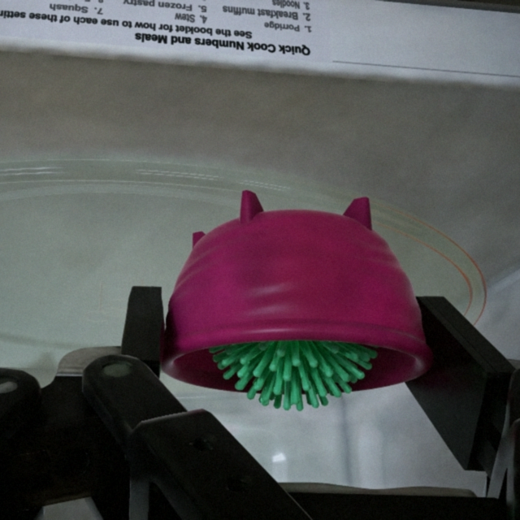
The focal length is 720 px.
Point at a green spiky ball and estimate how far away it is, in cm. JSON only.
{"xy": [263, 359], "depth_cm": 15.2}
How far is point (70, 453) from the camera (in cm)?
12.5
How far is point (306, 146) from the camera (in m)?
0.265
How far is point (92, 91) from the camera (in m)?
0.235
